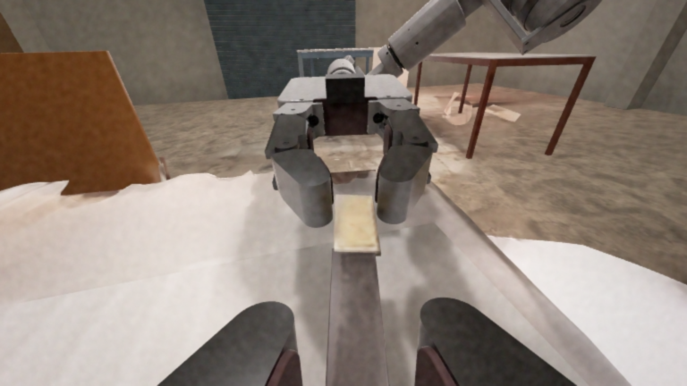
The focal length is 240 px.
Report the depth value at the spot at x=340, y=209. Roughly is fine. -> 0.17m
Work out how far the flat grey utensil near x=353, y=251 is from the camera's viewpoint. Roughly is fine. -> 0.13m
I want to know how far the spot at x=478, y=353 is from the camera. Roughly is fine. -> 0.06m
More than 0.08m between the camera and the spot at x=529, y=329? -> Yes
Of the spot at x=290, y=345 and the spot at x=455, y=255, which one is farther from the camera? -> The spot at x=455, y=255
Quick one: depth of the spot at x=11, y=375? Roughly is fine. -> 0.15m
